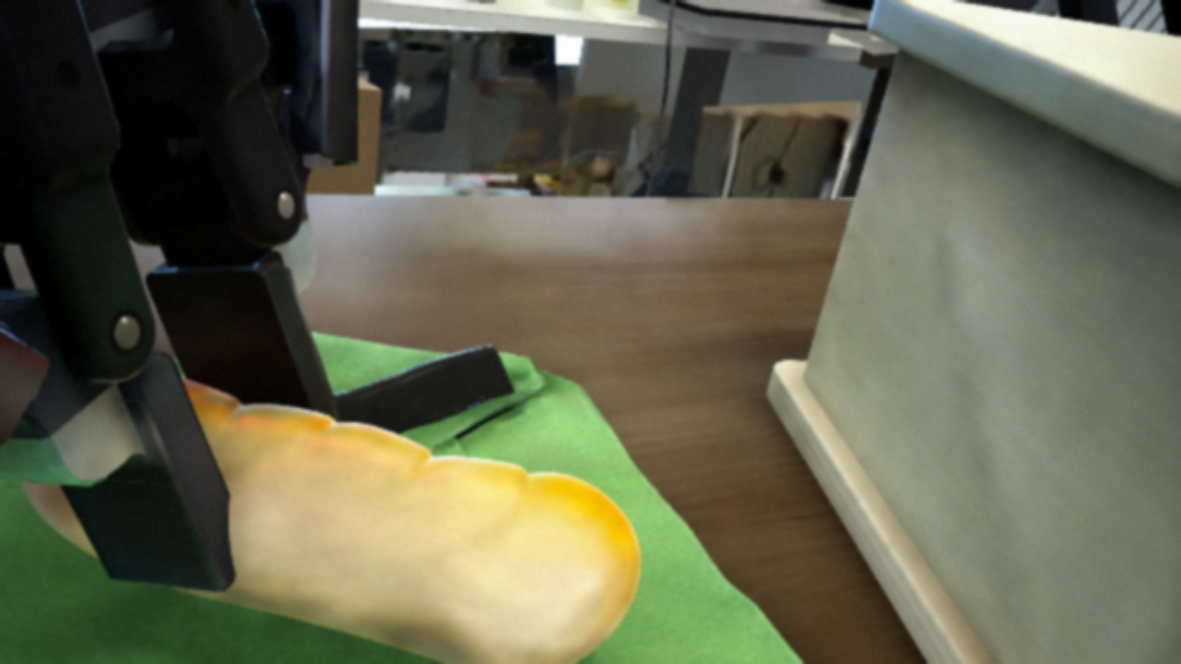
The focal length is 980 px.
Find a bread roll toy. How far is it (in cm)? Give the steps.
Location: (445, 556)
Endpoints: (231, 498), (631, 601)
Size in the image = √((631 − 231)² + (601 − 498)²) = 413 px
Real size ≈ 5.9 cm
Depth = focal length × real size ÷ size in the image = 980 × 5.9 ÷ 413 = 14.0 cm
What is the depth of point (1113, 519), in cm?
15.2
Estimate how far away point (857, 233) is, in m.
0.243
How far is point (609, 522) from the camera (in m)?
0.143
